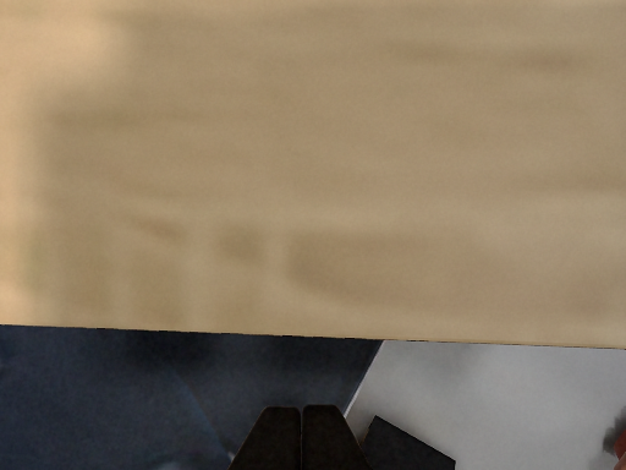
Depth-wise, along the approach, the spot at column 434, row 52 lies in front of the fingers by 0.5 cm.
Along the tool axis, the spot at column 325, row 23 sits beyond the tool tip by 0.9 cm.
Counting only the direction the gripper points, the spot at column 362, row 70 is ahead of the jaw tips by 0.6 cm.
The left/right gap between the gripper fingers and the spot at column 362, row 70 measures 0.6 cm to the right.
The arm's lateral step to align the jaws with the spot at column 434, row 52 is 1.3 cm to the right.
The left-right offset of the spot at column 325, row 23 with respect to the end effector is 0.3 cm to the right.
